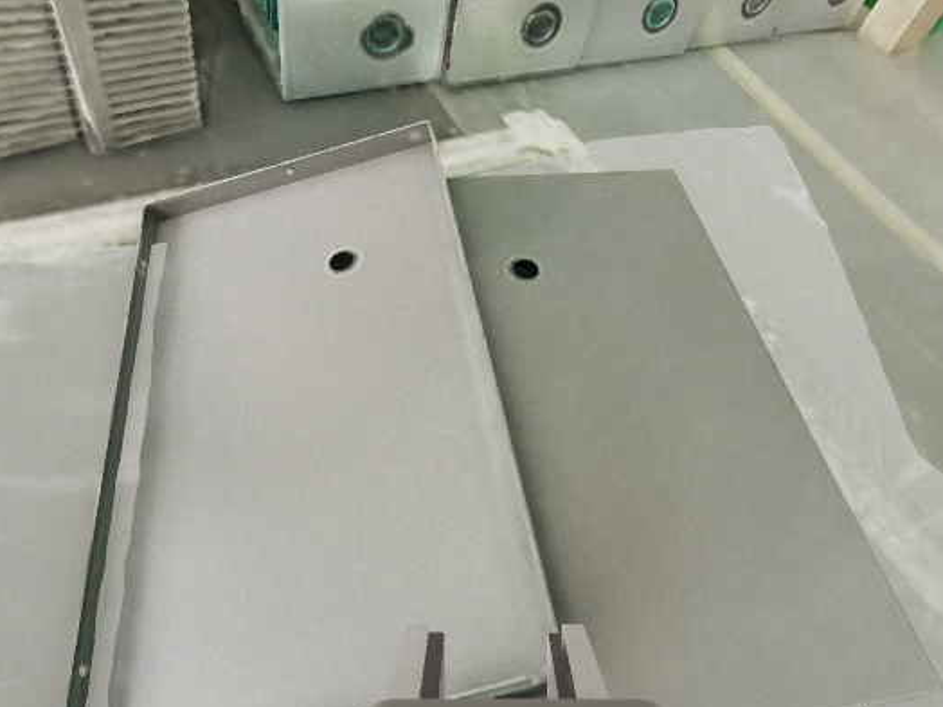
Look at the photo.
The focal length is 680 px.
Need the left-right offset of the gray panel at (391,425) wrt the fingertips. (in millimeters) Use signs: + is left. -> +35
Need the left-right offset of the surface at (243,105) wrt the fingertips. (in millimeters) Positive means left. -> +147
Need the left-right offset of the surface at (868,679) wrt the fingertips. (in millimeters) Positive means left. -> -113
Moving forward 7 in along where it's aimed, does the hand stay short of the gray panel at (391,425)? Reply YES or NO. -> NO
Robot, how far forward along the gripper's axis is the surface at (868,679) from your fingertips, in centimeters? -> 7.0
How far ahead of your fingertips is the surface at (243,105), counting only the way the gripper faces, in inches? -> 11.8
